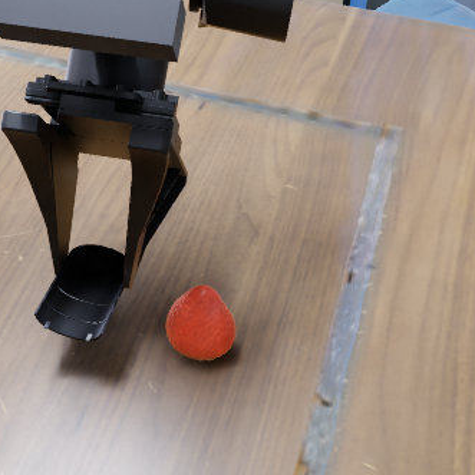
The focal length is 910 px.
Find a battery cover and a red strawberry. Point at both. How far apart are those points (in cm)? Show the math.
Battery cover: at (86, 306), depth ~ 54.5 cm
Red strawberry: at (194, 332), depth ~ 54.1 cm
Difference across the image ~ 6.6 cm
Depth difference = 54.5 - 54.1 = 0.4 cm
Distance = sqrt(difference across the image**2 + depth difference**2) = sqrt(6.6**2 + 0.4**2) = 6.6 cm
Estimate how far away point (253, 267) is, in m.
0.627
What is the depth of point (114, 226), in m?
0.655
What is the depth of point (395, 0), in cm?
182.8
